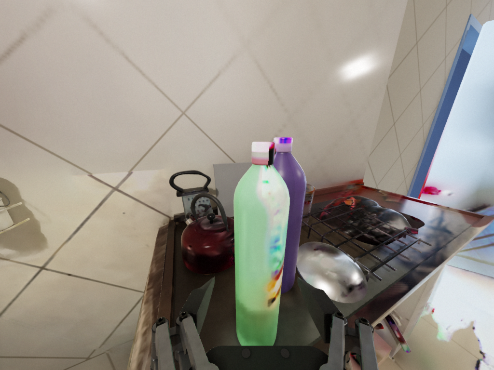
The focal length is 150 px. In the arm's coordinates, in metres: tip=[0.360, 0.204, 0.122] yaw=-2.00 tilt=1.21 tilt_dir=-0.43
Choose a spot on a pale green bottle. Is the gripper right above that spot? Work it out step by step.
Pale green bottle: at (260, 293)
Spot straight below the gripper: (252, 366)
Error right in the picture ≈ 0.009 m
Error up in the picture ≈ 0.009 m
Picture right, in the arm's axes = (cos(yaw), sin(yaw)) = (cos(-2.00), sin(-2.00)) = (-0.416, -0.909)
Picture up, in the arm's axes = (-sin(yaw), cos(yaw)) = (0.909, -0.416)
Move = error right × picture right + error up × picture up = 0.009 × (-0.416, -0.909) + 0.009 × (0.909, -0.416) = (0.004, -0.012) m
Target = tip + move = (0.360, 0.204) + (0.004, -0.012) = (0.364, 0.192) m
Length of the move = √(0.004² + (-0.012)²) = 0.013 m
Lined up (within 0.02 m)? 0.013 < 0.02, so yes
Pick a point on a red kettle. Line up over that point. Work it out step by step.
Red kettle: at (208, 250)
Spot straight below the gripper: (252, 366)
Error right in the picture ≈ -0.102 m
Error up in the picture ≈ 0.157 m
Picture right, in the arm's axes = (cos(yaw), sin(yaw)) = (cos(-2.00), sin(-2.00)) = (-0.416, -0.909)
Picture up, in the arm's axes = (-sin(yaw), cos(yaw)) = (0.909, -0.416)
Move = error right × picture right + error up × picture up = -0.102 × (-0.416, -0.909) + 0.157 × (0.909, -0.416) = (0.185, 0.027) m
Target = tip + move = (0.360, 0.204) + (0.185, 0.027) = (0.545, 0.231) m
Length of the move = √(0.185² + 0.027²) = 0.187 m
Lined up already (within 0.02 m)? 0.187 ≥ 0.02, so no
